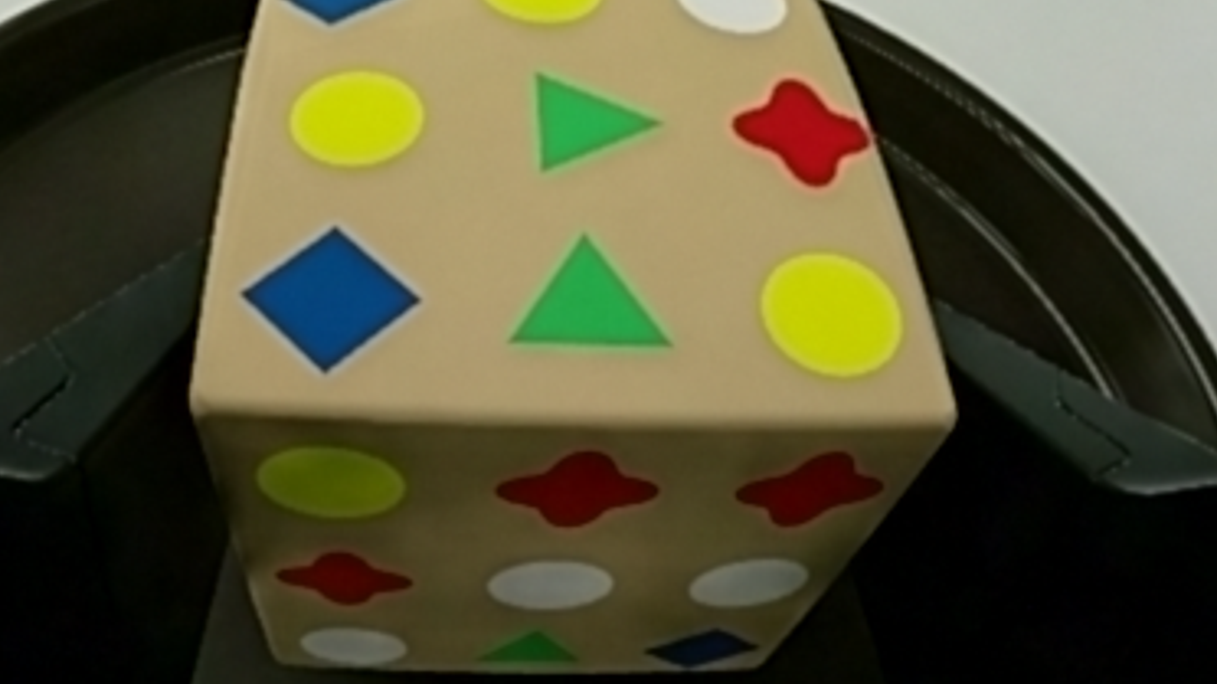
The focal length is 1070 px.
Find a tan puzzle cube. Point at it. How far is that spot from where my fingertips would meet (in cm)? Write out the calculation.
Where the fingertips would meet: at (523, 280), depth ≈ 11.2 cm
Tan puzzle cube: at (482, 328), depth ≈ 7.5 cm
Forward = object depth − fingertip depth = 7.5 − 11.2 = -3.7 cm
Right of the fingertips ≈ -0.5 cm
Down from the fingertips ≈ 0.2 cm
Straight-line distance = √(forward² + right² + down²) = √((-3.7)² + (-0.5)² + 0.2²) = 3.7 cm
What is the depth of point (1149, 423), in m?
0.070
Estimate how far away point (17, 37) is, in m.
0.194
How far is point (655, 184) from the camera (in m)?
0.084
